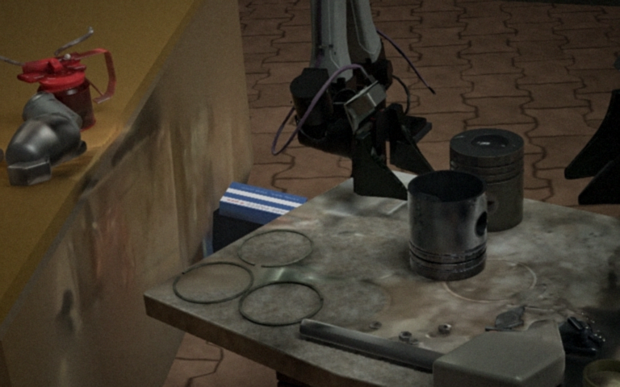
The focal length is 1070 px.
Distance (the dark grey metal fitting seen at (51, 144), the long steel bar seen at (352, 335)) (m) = 0.55
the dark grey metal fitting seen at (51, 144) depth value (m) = 1.55
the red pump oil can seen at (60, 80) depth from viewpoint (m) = 1.67
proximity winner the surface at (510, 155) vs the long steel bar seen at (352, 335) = long steel bar seen at (352, 335)
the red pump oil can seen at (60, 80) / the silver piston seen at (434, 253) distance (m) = 0.66
